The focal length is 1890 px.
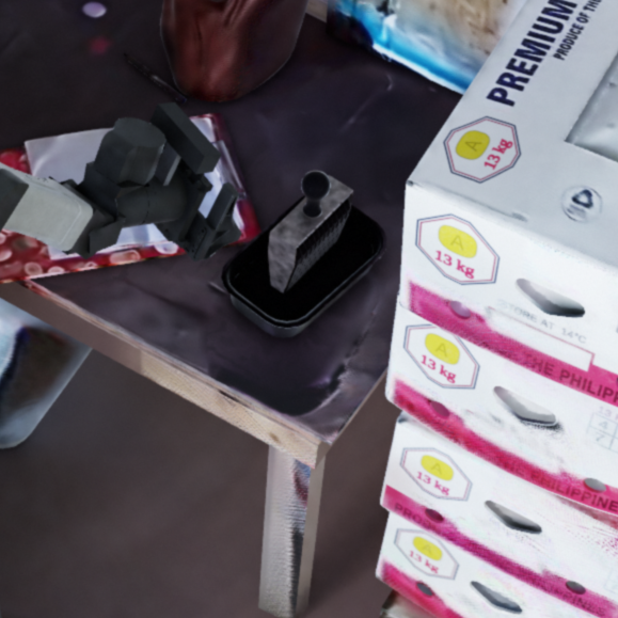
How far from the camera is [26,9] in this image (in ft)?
8.684

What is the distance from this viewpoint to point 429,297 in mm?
2040

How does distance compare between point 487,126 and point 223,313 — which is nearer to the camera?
point 487,126

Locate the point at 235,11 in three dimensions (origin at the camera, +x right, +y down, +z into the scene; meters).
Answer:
(-0.095, -0.386, 2.457)

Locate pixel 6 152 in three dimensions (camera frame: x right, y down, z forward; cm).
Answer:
(-39.6, -20.6, 248.2)

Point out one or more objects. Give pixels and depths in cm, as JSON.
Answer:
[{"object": "banana carton", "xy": [572, 224], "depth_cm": 187.7}, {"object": "stamp", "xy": [317, 219], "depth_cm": 229.8}]

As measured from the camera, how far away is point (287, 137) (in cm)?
254.7

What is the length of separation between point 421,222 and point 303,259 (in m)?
0.385

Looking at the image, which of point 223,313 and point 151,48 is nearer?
point 223,313

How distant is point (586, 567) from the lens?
2.334m

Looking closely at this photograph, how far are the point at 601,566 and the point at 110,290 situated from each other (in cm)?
69.6

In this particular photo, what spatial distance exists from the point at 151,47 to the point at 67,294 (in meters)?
0.440

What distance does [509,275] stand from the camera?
6.351 ft

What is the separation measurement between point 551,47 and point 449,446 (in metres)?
0.533

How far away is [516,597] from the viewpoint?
8.185ft

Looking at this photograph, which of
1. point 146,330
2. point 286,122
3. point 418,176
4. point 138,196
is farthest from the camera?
point 286,122

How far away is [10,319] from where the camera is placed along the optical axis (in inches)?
102.77

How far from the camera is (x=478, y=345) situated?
6.743ft
